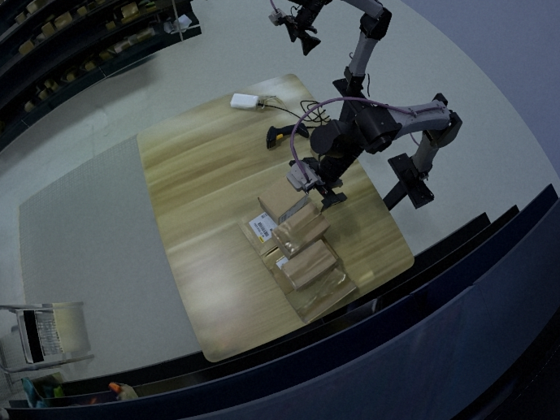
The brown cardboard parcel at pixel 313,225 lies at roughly 70.3 centimeters from the camera.
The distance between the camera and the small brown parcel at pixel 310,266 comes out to 69.5 centimeters.
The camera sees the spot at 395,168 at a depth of 97.0 centimeters.
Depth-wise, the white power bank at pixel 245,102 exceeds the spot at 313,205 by 34.1 centimeters.
